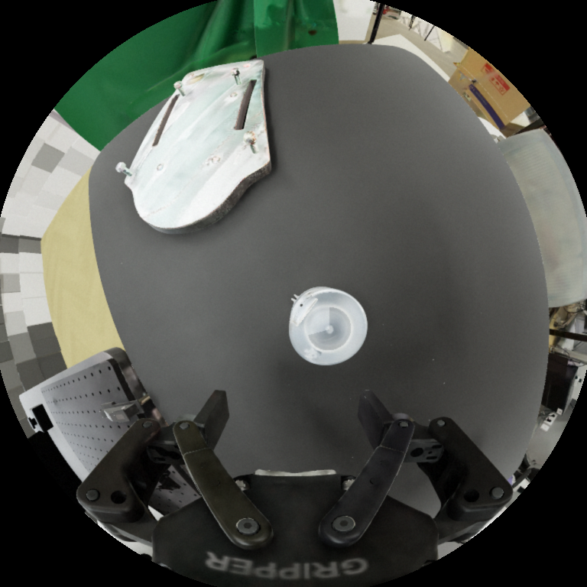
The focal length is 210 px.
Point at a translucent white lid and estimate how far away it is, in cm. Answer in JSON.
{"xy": [336, 337], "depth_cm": 14.7}
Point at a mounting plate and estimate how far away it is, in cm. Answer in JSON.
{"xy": [187, 192], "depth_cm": 17.2}
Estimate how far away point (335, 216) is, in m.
0.19
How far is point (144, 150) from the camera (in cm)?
16.9
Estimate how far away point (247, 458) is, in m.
0.21
